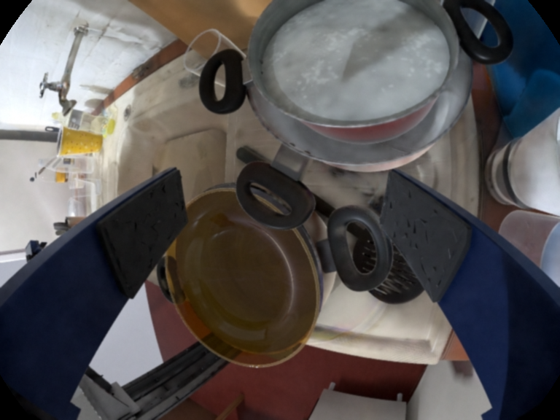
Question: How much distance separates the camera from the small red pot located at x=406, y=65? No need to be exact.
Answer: 5 in

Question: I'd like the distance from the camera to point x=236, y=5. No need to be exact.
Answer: 9 in

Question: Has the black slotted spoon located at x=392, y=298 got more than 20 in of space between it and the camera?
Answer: no

